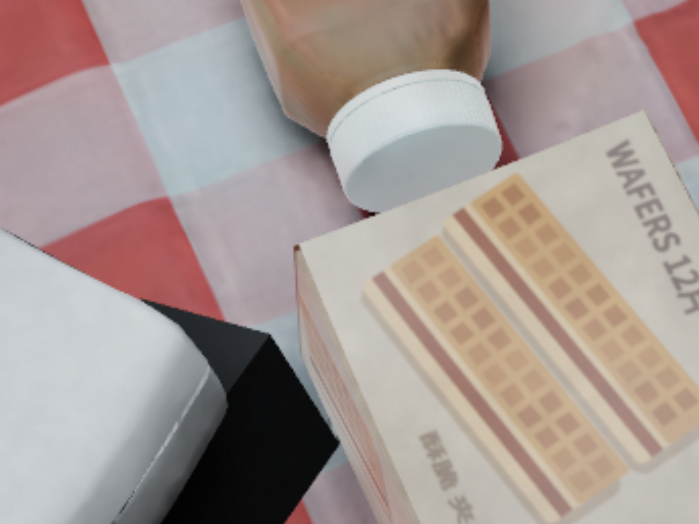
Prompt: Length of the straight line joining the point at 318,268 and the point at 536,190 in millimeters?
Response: 51 millimetres

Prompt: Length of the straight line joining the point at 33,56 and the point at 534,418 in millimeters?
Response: 178 millimetres

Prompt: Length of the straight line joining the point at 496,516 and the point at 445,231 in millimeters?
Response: 68 millimetres

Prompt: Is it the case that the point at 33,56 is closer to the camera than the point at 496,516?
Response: nope

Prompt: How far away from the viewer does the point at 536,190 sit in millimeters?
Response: 644 millimetres

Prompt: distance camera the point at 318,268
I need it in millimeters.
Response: 637 millimetres

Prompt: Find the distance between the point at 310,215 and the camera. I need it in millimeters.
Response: 704 millimetres

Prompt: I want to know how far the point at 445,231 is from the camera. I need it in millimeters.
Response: 640 millimetres

